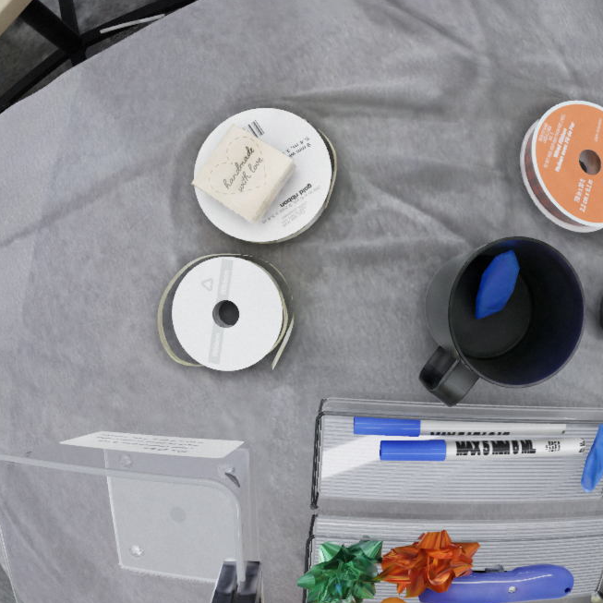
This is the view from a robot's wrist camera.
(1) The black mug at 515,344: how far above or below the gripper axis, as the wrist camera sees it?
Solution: 2.7 inches up.
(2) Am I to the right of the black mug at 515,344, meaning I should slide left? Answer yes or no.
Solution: no
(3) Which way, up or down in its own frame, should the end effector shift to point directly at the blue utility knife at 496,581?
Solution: It's down.
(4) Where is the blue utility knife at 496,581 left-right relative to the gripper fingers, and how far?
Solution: 6.5 inches to the right or so.
